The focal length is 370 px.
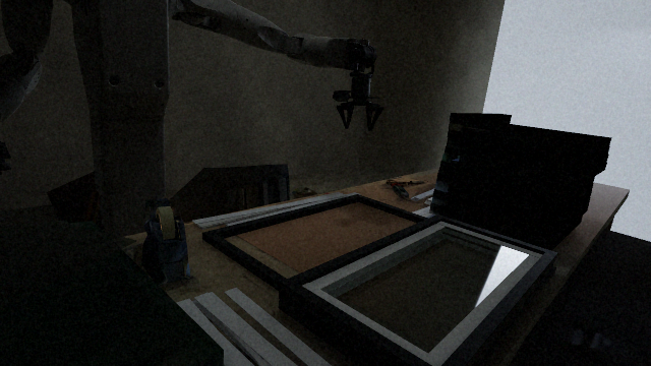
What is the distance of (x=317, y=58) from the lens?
1260mm

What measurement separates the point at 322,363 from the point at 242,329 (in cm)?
13.9

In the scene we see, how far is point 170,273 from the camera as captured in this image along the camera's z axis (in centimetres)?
71.5

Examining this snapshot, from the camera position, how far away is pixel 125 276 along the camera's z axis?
2.109ft

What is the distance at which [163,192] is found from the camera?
1256 millimetres

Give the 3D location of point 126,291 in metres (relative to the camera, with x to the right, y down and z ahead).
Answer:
(-0.315, 0.172, 0.585)

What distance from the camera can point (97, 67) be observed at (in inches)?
40.38

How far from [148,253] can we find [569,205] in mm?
1064

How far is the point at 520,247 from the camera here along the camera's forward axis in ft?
3.054

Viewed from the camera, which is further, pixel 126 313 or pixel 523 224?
pixel 523 224

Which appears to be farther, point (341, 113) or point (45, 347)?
point (341, 113)

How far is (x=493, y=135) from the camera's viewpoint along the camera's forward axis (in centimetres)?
102.5

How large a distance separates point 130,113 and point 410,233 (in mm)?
893

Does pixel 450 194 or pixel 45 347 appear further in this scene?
pixel 450 194

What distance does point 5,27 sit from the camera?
3.545 feet

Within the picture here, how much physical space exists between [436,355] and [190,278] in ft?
1.582

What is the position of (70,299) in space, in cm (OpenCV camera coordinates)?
(-38.1, 17.4, 55.2)
